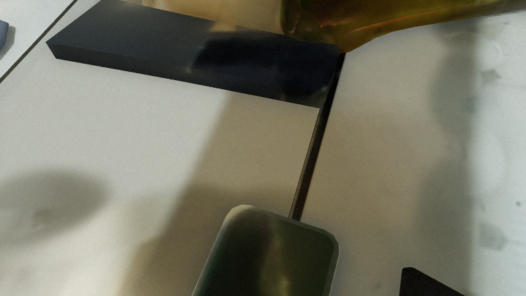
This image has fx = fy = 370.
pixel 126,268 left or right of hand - Left.
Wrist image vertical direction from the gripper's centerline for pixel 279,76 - Up.
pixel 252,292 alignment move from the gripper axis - 0.003 m to the left and 0.016 m down.
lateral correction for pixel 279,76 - 0.014 m to the right.
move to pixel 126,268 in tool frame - 0.054 m to the left, 0.021 m down and 0.041 m forward.
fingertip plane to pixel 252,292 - 0.020 m.
